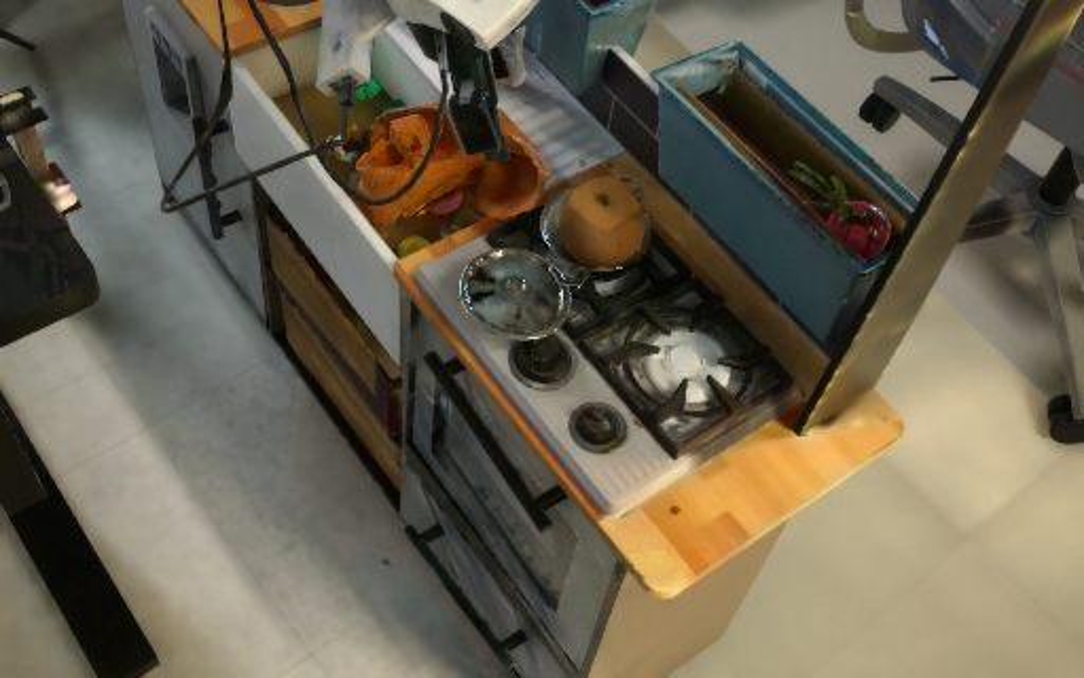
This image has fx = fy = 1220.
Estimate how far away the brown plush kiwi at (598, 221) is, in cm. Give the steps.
True size ~ 7.4 cm
Edge pixels: (558, 221), (643, 221)
Size in pixels = 643 - 558 = 85 px
Depth = focal length * true size / size in pixels = 1220 * 7.4 / 85 = 106.2 cm
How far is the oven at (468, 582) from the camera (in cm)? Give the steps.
True size ~ 5.2 cm
Edge pixels: (451, 595), (487, 568)
Size in pixels = sqrt((487 - 451)**2 + (595 - 568)**2) = 45 px
Depth = focal length * true size / size in pixels = 1220 * 5.2 / 45 = 141.0 cm
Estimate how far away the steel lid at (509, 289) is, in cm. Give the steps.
True size ~ 9.9 cm
Edge pixels: (476, 256), (552, 332)
Size in pixels = sqrt((552 - 476)**2 + (332 - 256)**2) = 107 px
Depth = focal length * true size / size in pixels = 1220 * 9.9 / 107 = 112.9 cm
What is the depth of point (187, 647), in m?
1.488
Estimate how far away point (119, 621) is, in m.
1.464
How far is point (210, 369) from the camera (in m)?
1.720
